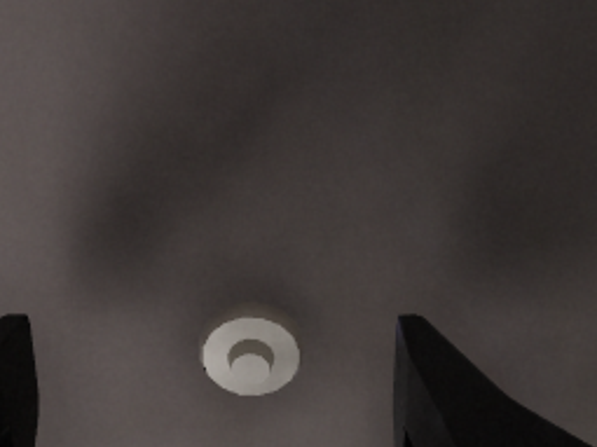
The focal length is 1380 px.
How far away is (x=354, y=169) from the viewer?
165mm

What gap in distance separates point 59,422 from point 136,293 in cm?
2.4

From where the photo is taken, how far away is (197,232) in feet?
0.556

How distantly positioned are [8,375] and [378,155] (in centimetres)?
5.0

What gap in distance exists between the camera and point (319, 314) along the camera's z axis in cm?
17.6

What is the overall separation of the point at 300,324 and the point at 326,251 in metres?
0.011

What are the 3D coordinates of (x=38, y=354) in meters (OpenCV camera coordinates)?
(-0.034, 0.017, 0.179)

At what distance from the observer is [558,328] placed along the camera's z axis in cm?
17.7

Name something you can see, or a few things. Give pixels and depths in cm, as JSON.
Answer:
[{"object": "grey ring", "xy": [265, 359], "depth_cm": 16.9}]

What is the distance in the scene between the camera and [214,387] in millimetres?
182

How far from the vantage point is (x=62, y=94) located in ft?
0.524

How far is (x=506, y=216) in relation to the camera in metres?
0.168

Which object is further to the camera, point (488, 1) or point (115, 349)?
point (115, 349)

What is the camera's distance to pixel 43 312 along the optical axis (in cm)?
17.6

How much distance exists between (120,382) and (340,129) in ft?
0.154

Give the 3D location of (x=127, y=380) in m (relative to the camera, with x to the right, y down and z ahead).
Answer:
(-0.022, 0.021, 0.181)
